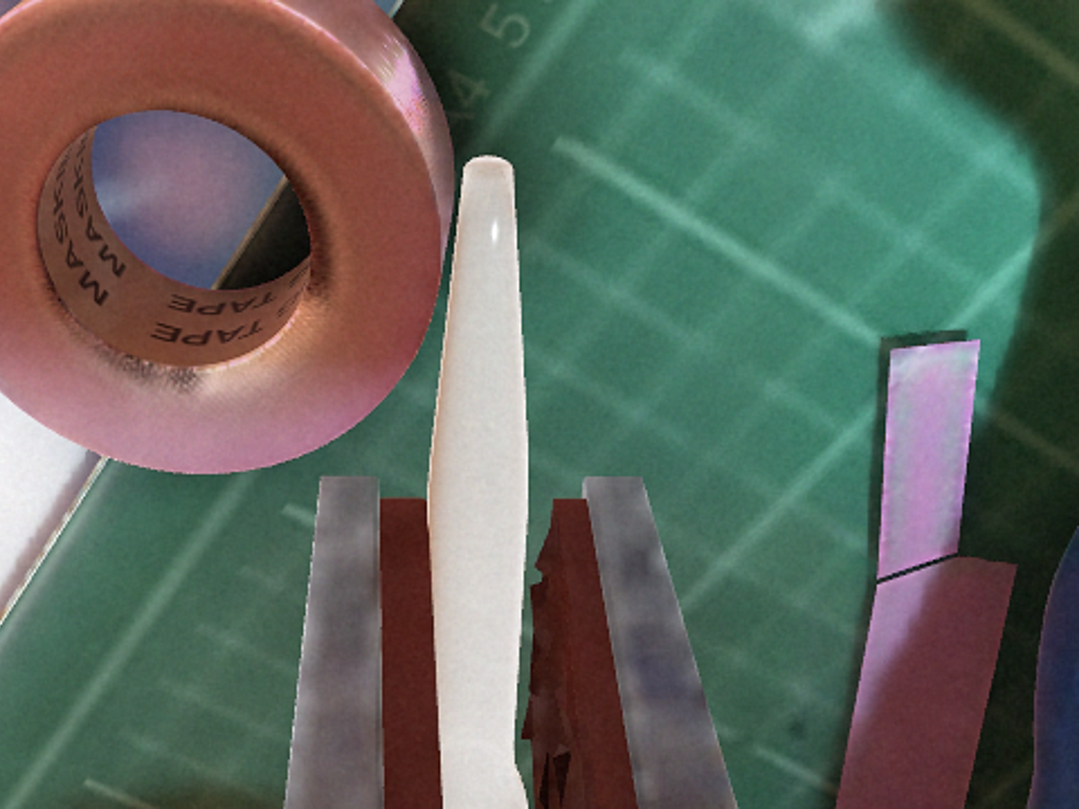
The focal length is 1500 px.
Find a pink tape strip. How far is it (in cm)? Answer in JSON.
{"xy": [900, 688], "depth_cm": 16.9}
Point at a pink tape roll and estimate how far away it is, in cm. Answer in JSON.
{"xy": [183, 403], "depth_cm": 13.3}
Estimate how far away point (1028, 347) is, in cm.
14.7
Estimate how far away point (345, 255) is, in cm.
12.4
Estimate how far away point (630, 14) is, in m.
0.131
